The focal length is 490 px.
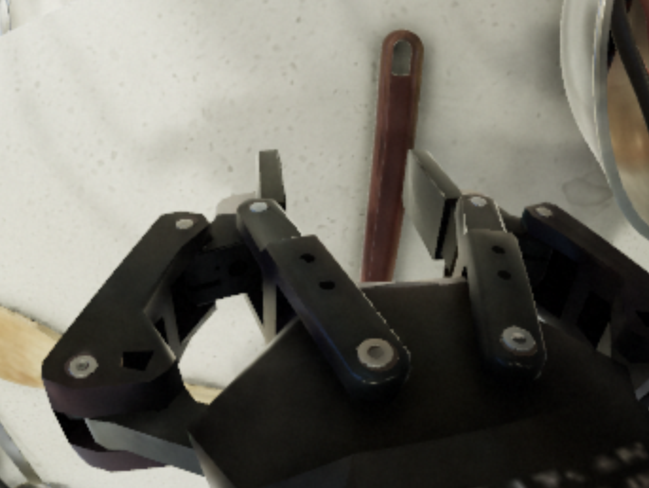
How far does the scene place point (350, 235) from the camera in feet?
0.870

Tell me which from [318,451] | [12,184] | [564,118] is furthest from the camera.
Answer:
[564,118]

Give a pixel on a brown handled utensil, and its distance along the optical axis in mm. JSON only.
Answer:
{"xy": [388, 212], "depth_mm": 254}

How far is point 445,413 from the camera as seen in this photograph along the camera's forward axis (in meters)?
0.071

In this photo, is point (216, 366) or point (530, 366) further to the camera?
point (216, 366)

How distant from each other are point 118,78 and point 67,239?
92 millimetres

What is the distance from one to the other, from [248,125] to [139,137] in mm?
53

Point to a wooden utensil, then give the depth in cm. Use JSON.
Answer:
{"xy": [17, 337], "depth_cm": 25.2}

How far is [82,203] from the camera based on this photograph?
0.748ft

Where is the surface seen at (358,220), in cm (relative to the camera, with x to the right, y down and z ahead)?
(1.8, -1.3, 26.2)

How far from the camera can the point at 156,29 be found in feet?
0.643

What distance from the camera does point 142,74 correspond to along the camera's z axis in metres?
0.205

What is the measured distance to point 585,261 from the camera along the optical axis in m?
0.111

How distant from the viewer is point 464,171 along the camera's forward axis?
259mm

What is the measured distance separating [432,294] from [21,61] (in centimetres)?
21.0

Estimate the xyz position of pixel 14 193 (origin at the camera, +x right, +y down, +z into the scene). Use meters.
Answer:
(-0.161, -0.027, 0.217)

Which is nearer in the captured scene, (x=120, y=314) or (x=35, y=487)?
(x=120, y=314)

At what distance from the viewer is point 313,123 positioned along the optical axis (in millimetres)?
232

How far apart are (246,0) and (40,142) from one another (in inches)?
4.79
